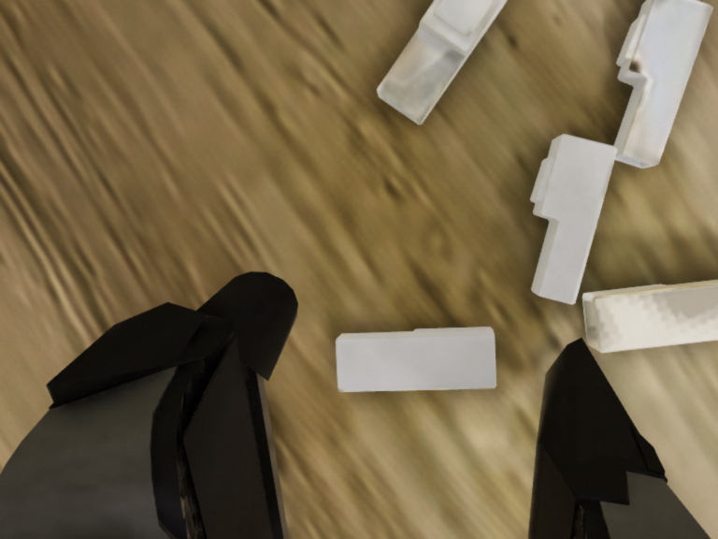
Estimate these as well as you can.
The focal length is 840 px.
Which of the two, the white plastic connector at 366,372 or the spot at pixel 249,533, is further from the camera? white plastic connector at 366,372
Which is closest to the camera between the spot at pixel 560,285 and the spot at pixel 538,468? spot at pixel 538,468
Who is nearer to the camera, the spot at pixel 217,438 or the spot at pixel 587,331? spot at pixel 217,438
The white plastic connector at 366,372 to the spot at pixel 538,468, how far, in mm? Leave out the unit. 36
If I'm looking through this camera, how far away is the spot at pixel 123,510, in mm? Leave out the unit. 82
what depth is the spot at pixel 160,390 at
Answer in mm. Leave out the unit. 88
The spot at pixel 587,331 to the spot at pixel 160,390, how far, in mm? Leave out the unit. 79
